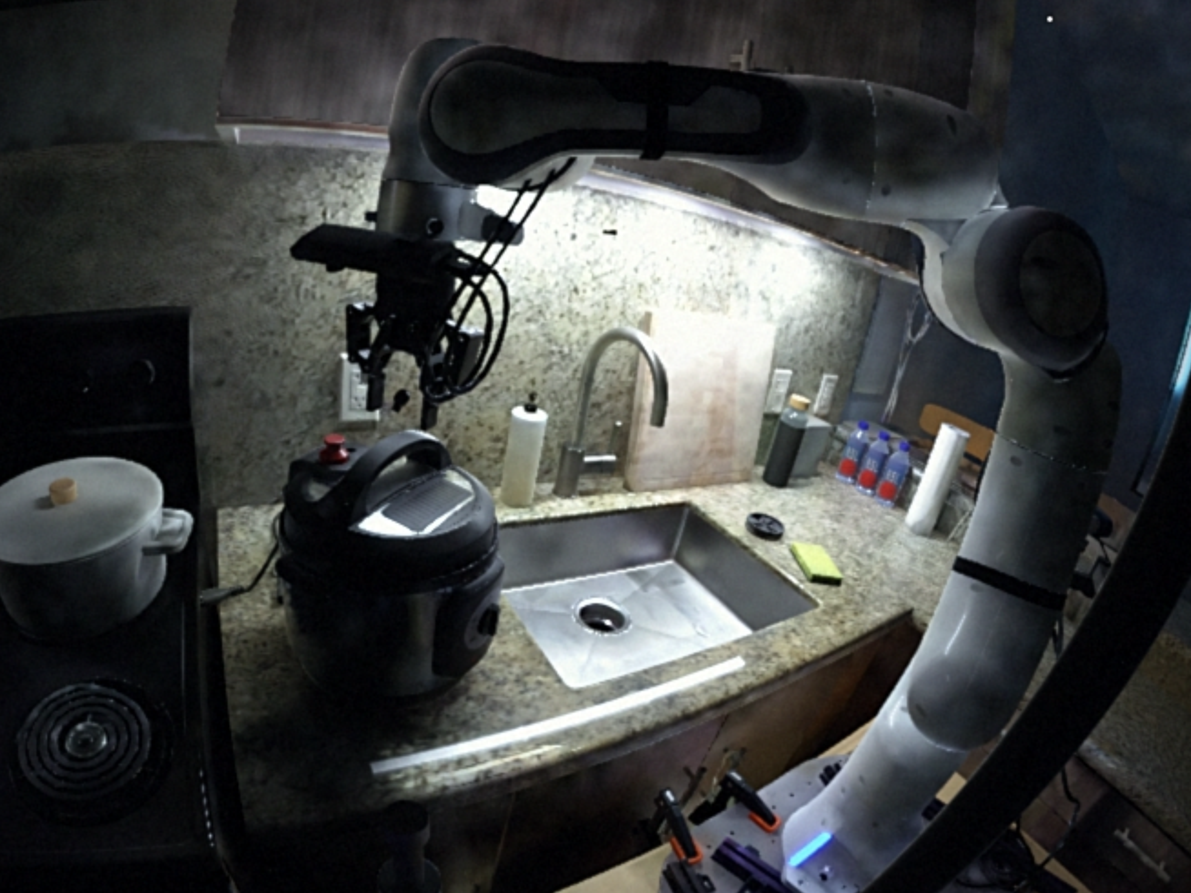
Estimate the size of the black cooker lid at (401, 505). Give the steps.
Physical span ≈ 21.5 cm
Opposite edges: (285, 505), (495, 505)
Span in the image = 495 - 285 = 210 px
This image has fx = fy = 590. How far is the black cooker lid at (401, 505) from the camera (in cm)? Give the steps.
Distance = focal length × physical span / span in the image = 590 × 21.5 / 210 = 60.4 cm
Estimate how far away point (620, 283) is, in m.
1.068
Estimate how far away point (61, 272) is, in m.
0.623
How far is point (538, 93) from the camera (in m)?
0.312
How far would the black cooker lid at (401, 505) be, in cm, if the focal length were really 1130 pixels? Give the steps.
Distance = focal length × physical span / span in the image = 1130 × 21.5 / 210 = 115.7 cm
